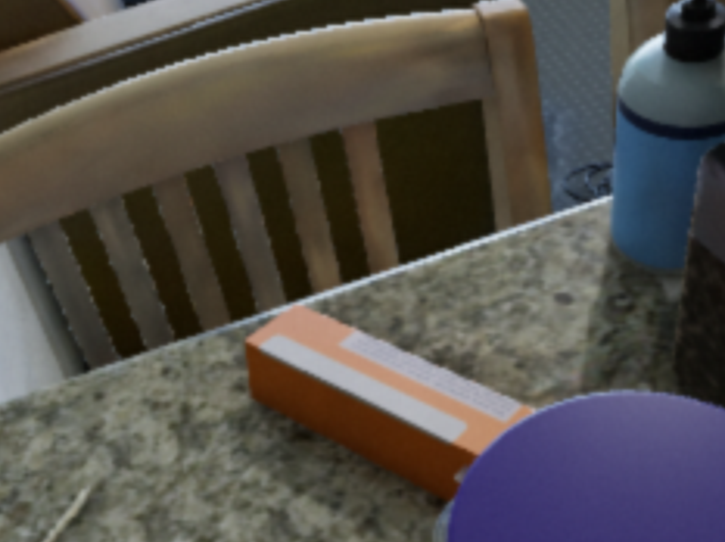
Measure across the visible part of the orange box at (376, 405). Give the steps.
Real size ≈ 5.8 cm
Edge pixels: (355, 454), (401, 352)
Size in pixels = sqrt((401 - 355)^2 + (454 - 352)^2) = 112 px
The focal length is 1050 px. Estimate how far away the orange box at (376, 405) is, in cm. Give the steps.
Distance from the camera = focal length * real size / size in pixels = 1050 * 5.8 / 112 = 54.4 cm
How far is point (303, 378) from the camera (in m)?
0.542
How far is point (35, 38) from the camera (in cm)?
144.7
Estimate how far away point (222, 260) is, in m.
1.691
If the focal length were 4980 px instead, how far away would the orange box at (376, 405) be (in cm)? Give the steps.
Distance from the camera = focal length * real size / size in pixels = 4980 * 5.8 / 112 = 257.9 cm
